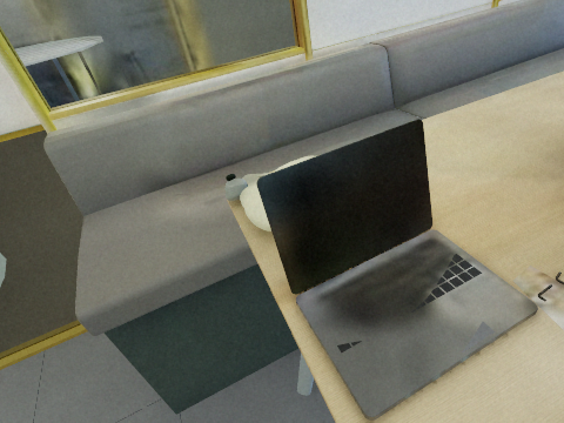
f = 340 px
1. Quick one: depth of point (178, 383)?
A. 1389 mm B. 461 mm C. 800 mm
A
2. i need the depth for the laptop located at (376, 186)
A. 535 mm B. 916 mm
A
3. How far away from the viewer does point (432, 128) sit?
A. 931 mm B. 4476 mm C. 2041 mm D. 9813 mm
A
4. What depth would a depth sensor at the camera report for point (440, 242)?
A. 574 mm B. 1101 mm
A
